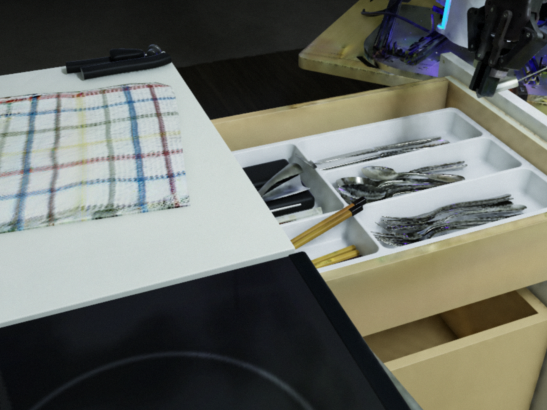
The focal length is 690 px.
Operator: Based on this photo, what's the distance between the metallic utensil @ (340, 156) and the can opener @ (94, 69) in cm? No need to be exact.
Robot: 38
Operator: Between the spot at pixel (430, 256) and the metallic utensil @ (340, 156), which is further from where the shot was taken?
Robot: metallic utensil @ (340, 156)
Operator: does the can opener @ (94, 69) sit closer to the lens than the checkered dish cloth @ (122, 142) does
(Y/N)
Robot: N.
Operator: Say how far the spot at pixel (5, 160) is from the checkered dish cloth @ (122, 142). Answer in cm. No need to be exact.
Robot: 12
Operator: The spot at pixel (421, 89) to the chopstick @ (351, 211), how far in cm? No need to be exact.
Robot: 33
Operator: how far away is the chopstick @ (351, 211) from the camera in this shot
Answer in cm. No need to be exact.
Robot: 85
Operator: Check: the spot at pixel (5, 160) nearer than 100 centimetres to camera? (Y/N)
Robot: Y.
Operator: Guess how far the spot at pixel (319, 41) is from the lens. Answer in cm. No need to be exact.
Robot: 146
